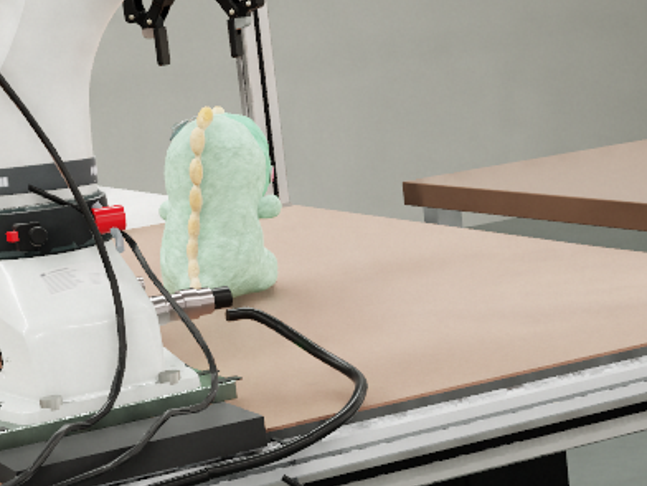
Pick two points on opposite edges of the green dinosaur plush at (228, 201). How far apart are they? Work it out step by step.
Real span ≈ 11.3 cm
Edge pixels: (168, 198), (280, 204)
Apparent span = √((280 - 168)² + (204 - 198)²) = 112 px
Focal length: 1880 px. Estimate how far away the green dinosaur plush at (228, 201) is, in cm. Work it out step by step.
Distance = focal length × real span / apparent span = 1880 × 11.3 / 112 = 189.7 cm
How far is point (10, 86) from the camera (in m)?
1.320
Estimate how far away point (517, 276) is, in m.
1.830
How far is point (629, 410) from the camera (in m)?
1.473
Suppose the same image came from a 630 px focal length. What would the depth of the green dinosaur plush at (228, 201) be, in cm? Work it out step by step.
Distance = focal length × real span / apparent span = 630 × 11.3 / 112 = 63.6 cm
